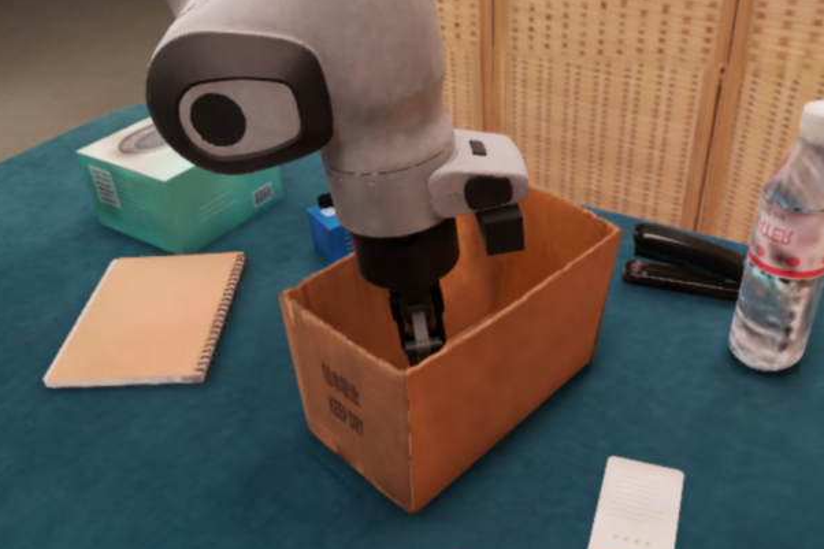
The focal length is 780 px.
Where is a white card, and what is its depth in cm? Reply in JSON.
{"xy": [650, 499], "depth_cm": 58.1}
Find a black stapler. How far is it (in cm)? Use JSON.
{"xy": [720, 281], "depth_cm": 76.4}
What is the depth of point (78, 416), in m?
0.706
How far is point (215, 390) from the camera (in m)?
0.719
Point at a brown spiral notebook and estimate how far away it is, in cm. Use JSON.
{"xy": [179, 301], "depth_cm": 82.1}
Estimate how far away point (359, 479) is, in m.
0.621
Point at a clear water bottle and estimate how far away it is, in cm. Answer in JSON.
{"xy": [795, 288], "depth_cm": 61.4}
